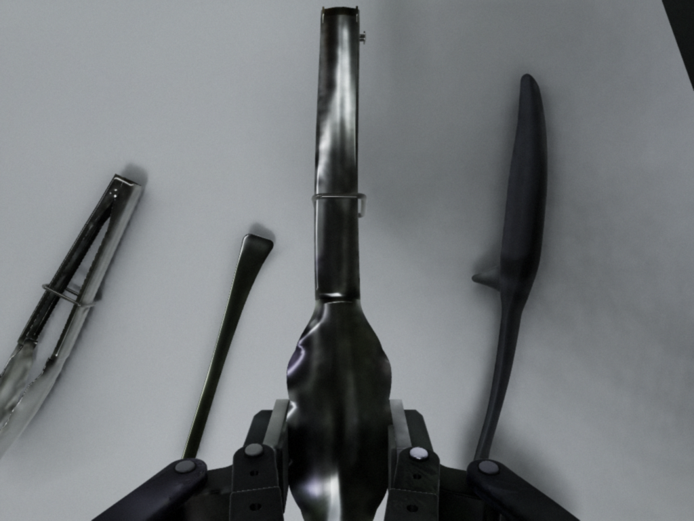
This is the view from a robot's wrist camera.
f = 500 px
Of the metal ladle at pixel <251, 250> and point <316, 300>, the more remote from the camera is the metal ladle at pixel <251, 250>.
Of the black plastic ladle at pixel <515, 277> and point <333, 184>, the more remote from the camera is the black plastic ladle at pixel <515, 277>.
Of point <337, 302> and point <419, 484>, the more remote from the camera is point <337, 302>.
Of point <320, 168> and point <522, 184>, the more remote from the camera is point <522, 184>.
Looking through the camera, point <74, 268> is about 332 mm away.
